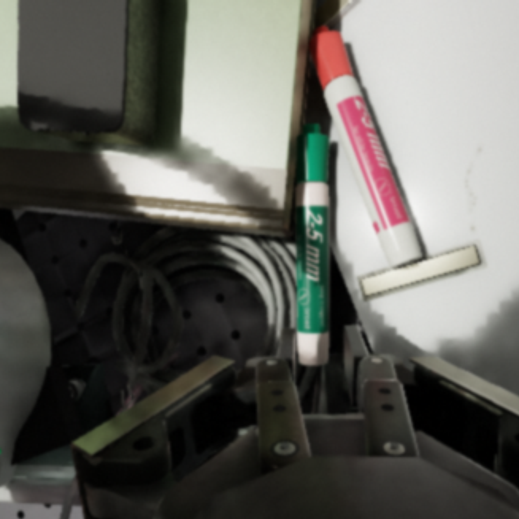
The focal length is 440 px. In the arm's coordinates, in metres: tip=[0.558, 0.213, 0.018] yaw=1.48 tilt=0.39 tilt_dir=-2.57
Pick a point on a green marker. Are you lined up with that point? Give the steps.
Green marker: at (308, 343)
Going straight down, the gripper lands at: (338, 340)
Gap right in the image ≈ -0.010 m
Gap up in the image ≈ 0.001 m
Image right, in the arm's axes = (cos(yaw), sin(yaw)) = (cos(1.48), sin(1.48)) = (0.091, 0.996)
Image up, in the arm's axes = (-sin(yaw), cos(yaw)) = (-0.996, 0.091)
Move = gap right · image right + gap up · image up = -0.010 · (0.091, 0.996) + 0.001 · (-0.996, 0.091) = (-0.002, -0.010) m
New position = tip + move = (0.558, 0.213) + (-0.002, -0.010) = (0.556, 0.203) m
Length of the move = √((-0.002)² + (-0.010)²) = 0.010 m
Lined up (within 0.02 m)? 0.010 < 0.02, so yes
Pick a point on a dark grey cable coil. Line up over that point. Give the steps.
Dark grey cable coil: at (167, 242)
Going straight down, the gripper lands at: (338, 340)
Gap right in the image ≈ -0.106 m
Gap up in the image ≈ 0.061 m
Image right, in the arm's axes = (cos(yaw), sin(yaw)) = (cos(1.48), sin(1.48)) = (0.091, 0.996)
Image up, in the arm's axes = (-sin(yaw), cos(yaw)) = (-0.996, 0.091)
Move = gap right · image right + gap up · image up = -0.106 · (0.091, 0.996) + 0.061 · (-0.996, 0.091) = (-0.070, -0.100) m
New position = tip + move = (0.558, 0.213) + (-0.070, -0.100) = (0.488, 0.113) m
Length of the move = √((-0.070)² + (-0.100)²) = 0.122 m
Lined up to begin with (within 0.02 m)? 0.122 ≥ 0.02, so no
